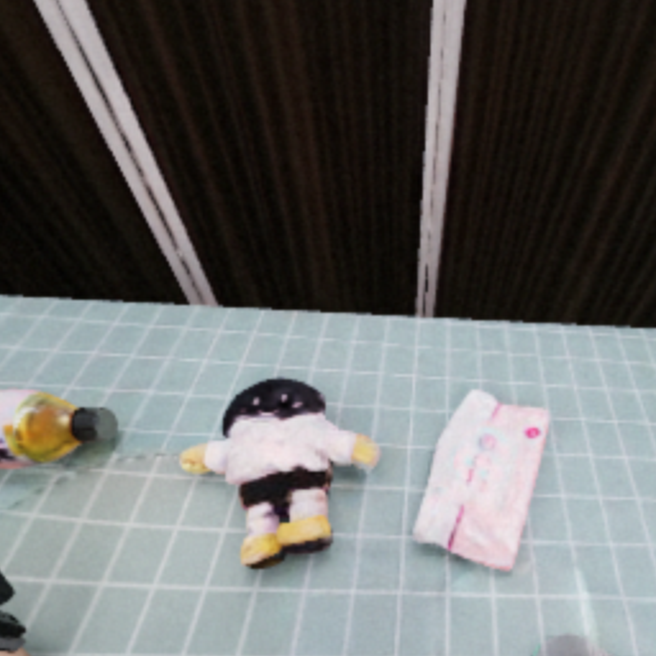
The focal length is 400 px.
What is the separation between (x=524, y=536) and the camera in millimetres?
293

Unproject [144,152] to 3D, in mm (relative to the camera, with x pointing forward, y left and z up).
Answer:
(913, 260, 265)

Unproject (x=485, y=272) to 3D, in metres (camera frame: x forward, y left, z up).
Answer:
(0.872, -0.365, 0.116)

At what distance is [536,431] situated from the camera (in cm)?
35.3

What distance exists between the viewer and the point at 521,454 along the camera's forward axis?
1.096 feet

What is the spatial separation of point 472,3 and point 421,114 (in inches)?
6.08

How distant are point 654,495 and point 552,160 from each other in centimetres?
59.9

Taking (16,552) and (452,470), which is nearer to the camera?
(452,470)

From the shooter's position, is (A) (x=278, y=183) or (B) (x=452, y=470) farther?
(A) (x=278, y=183)

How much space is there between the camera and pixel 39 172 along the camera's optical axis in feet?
3.13

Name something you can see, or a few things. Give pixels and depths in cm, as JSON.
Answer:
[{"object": "doll", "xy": [290, 436], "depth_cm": 37.2}]

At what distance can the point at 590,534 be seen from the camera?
28.0cm

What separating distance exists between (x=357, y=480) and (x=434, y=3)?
0.67m

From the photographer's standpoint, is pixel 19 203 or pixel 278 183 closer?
pixel 278 183

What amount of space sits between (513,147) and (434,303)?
37.3cm

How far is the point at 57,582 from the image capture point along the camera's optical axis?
0.35 meters

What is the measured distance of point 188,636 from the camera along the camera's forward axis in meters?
0.30

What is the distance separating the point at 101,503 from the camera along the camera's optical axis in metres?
0.40
